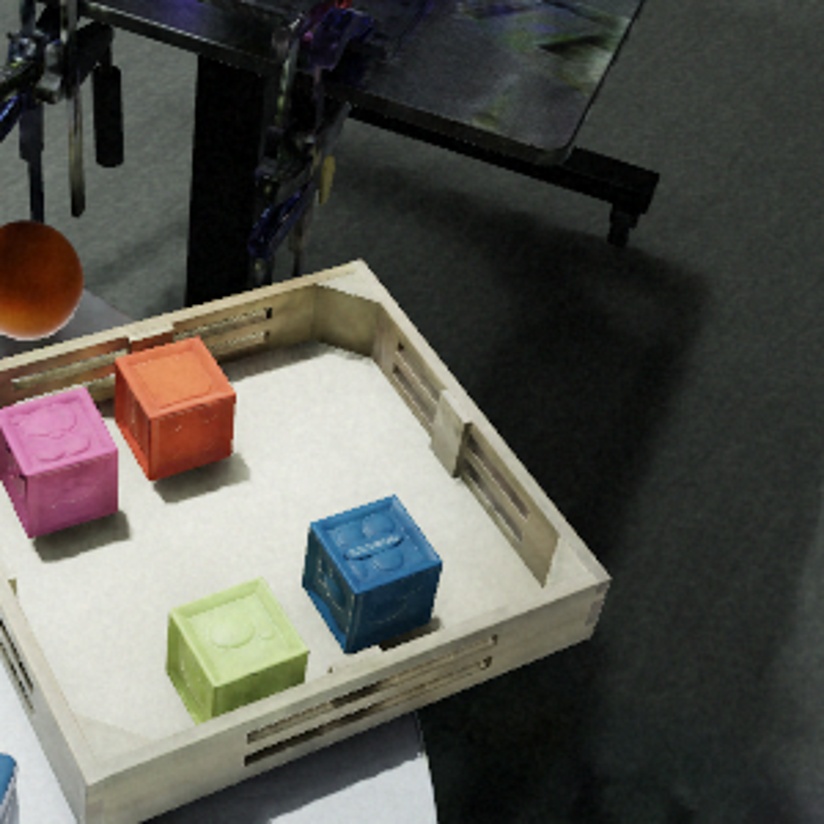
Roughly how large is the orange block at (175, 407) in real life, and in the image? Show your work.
True span ≈ 7.4 cm
Edges: (158, 346), (192, 468)
Apparent span = √((192 − 158)² + (468 − 346)²) = 127 px
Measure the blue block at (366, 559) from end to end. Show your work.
True span ≈ 7.5 cm
Edges: (348, 511), (396, 636)
Apparent span = √((396 − 348)² + (636 − 511)²) = 134 px
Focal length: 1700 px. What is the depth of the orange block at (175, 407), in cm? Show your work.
Distance from the camera = focal length × true span / apparent span = 1700 × 7.4 / 127 = 99.1 cm
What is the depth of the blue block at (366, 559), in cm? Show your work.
Distance from the camera = focal length × true span / apparent span = 1700 × 7.5 / 134 = 95.1 cm
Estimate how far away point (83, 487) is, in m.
0.941
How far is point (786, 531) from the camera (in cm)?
205.3
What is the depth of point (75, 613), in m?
0.914
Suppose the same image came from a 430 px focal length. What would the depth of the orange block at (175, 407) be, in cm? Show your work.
Distance from the camera = focal length × true span / apparent span = 430 × 7.4 / 127 = 25.1 cm
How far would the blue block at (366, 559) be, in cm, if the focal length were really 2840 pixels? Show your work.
Distance from the camera = focal length × true span / apparent span = 2840 × 7.5 / 134 = 159.0 cm
